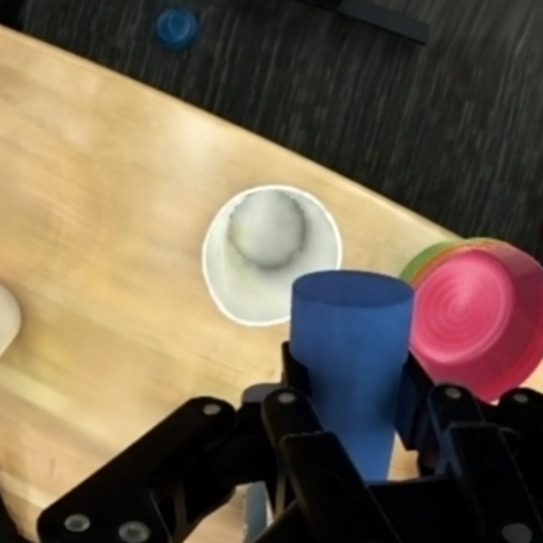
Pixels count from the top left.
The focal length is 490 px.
The empty white cup at (x=288, y=242) has a depth from the camera of 13.7 in.
Of point (x=8, y=2) and point (x=172, y=308), the camera is farther from point (x=8, y=2).
Measured in 3D, the distance from the empty white cup at (x=288, y=242) to point (x=214, y=190) is 2.6 in.
Of point (x=214, y=190) and point (x=530, y=79), the camera is farther from point (x=530, y=79).
Point (x=339, y=106) is at a depth of 50.6 in.
Relative to the camera, point (x=283, y=288) sits at a depth of 12.4 in.
From the lens, point (x=41, y=281) is about 14.1 in away.
